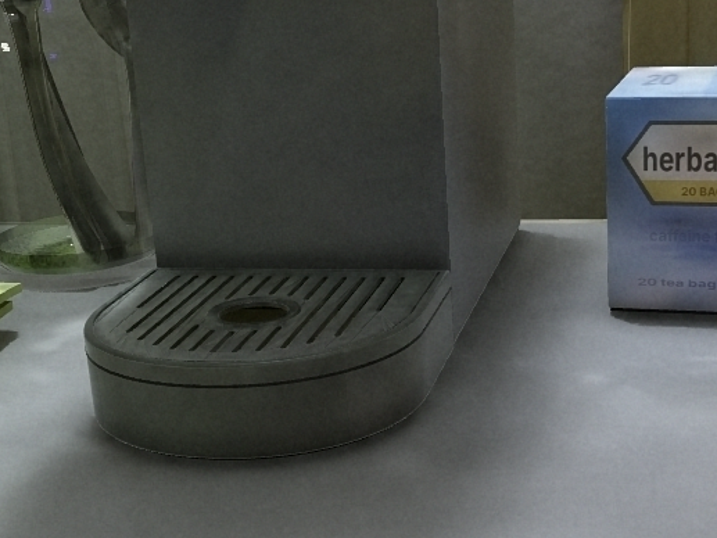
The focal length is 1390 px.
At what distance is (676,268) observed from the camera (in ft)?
1.63

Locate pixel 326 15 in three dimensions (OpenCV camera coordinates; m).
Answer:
(-0.010, -0.082, 0.456)

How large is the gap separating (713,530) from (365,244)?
0.17 meters

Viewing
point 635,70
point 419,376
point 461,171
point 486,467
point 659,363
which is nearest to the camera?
point 486,467

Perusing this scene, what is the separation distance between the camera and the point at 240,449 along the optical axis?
400 mm

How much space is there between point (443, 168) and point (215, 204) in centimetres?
8.2

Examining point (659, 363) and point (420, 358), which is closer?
point (420, 358)

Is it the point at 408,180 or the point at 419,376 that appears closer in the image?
the point at 419,376

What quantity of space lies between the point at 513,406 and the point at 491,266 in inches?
5.20

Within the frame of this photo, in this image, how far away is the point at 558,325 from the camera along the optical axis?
1.645 ft

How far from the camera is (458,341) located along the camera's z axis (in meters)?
0.49

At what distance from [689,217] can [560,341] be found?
64 millimetres

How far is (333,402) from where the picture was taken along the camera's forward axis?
0.40 m

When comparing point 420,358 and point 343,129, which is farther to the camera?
point 343,129

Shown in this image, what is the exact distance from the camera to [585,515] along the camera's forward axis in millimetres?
356

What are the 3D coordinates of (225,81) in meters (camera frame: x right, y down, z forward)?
(-0.045, -0.063, 0.471)

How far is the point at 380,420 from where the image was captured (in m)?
0.41

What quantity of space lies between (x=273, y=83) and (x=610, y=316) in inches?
5.88

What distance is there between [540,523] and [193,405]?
0.11 m

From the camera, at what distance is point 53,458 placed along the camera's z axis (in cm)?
41.6

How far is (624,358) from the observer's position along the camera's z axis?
0.46 meters

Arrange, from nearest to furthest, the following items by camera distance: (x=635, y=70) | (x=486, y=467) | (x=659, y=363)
(x=486, y=467)
(x=659, y=363)
(x=635, y=70)

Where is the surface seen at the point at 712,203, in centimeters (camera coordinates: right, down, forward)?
(12.4, -2.3, 48.5)
